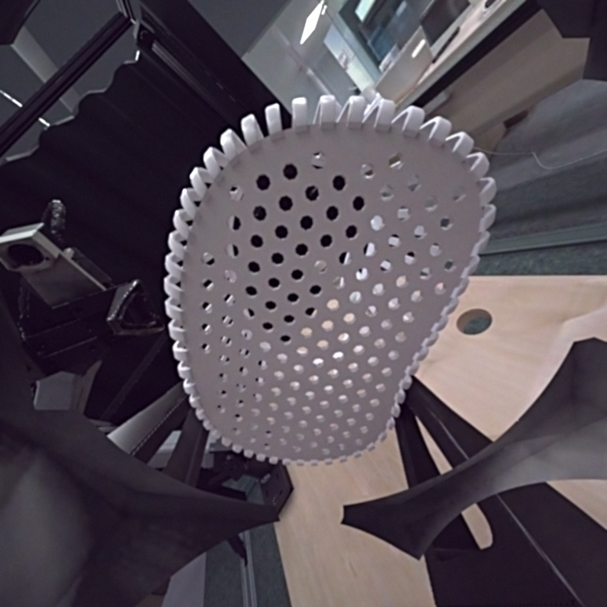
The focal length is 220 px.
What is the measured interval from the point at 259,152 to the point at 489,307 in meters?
0.425

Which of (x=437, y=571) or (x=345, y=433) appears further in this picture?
(x=345, y=433)

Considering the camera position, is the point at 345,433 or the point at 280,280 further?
the point at 345,433

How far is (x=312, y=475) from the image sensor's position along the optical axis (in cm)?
42.6

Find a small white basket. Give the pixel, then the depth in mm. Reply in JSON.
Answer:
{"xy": [342, 156], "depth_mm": 50}

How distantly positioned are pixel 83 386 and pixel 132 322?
0.646ft

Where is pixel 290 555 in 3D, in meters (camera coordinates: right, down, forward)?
(-0.022, 0.429, 0.370)

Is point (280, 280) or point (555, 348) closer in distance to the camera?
point (280, 280)

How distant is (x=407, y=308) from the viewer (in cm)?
6.6

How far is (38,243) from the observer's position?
200mm

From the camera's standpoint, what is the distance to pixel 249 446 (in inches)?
3.33

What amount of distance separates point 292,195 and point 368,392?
2.69 inches

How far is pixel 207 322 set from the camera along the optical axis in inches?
2.53

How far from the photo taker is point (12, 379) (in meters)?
0.012

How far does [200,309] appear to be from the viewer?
0.206ft

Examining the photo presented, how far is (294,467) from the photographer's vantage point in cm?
47.3

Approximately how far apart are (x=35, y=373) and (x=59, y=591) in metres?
0.331

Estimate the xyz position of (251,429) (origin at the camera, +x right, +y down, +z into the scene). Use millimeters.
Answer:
(-19, 47, 81)
